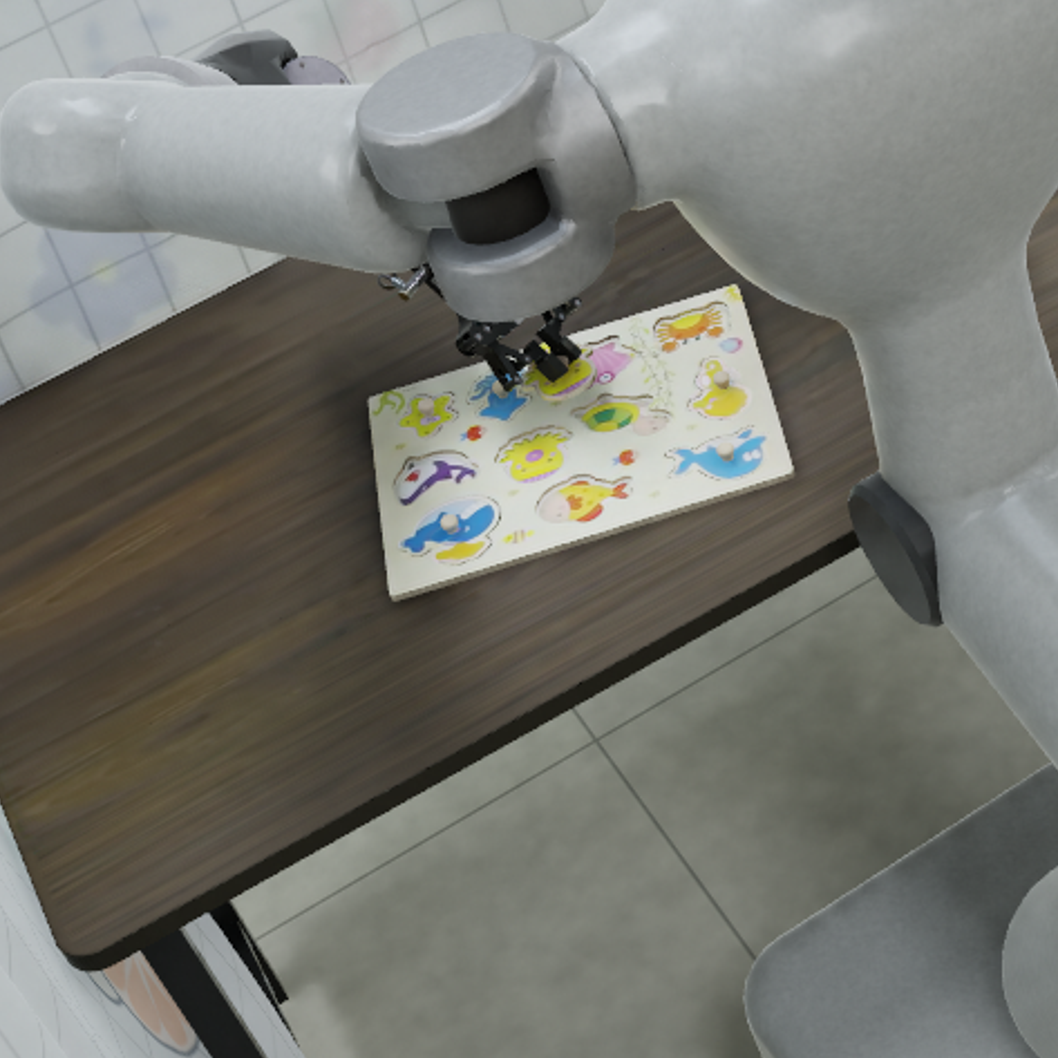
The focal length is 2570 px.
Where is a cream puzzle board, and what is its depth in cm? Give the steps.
Location: (571, 473)
Opposite edges: (378, 500), (766, 380)
Span in pixels = sqrt((766 - 378)^2 + (500 - 380)^2) = 406 px
Actual span: about 29.9 cm
Distance from the camera = focal length * actual span / span in pixels = 2570 * 29.9 / 406 = 189.3 cm
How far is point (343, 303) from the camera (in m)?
2.086
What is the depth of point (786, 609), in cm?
274.3
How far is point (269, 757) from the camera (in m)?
1.742
